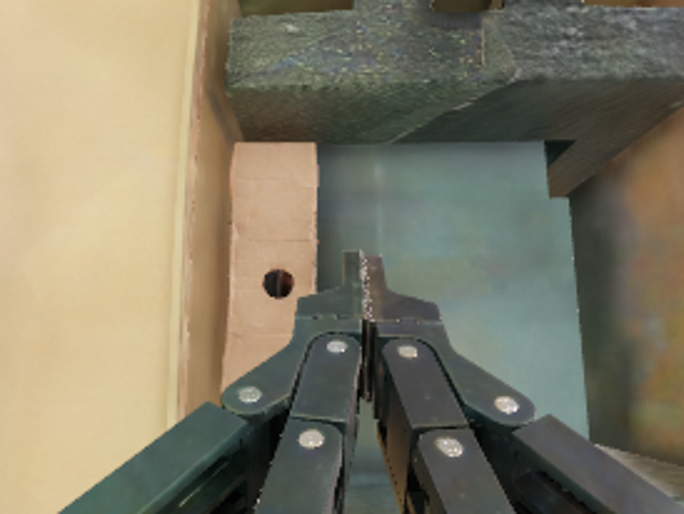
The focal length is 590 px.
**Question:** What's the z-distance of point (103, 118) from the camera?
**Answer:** 0.277 m.

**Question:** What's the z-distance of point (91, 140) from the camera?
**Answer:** 0.275 m.

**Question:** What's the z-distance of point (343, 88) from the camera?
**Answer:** 0.308 m.

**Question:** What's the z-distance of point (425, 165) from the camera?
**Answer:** 0.390 m.

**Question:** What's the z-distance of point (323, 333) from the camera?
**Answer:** 0.124 m.

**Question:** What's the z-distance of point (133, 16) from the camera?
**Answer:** 0.286 m.

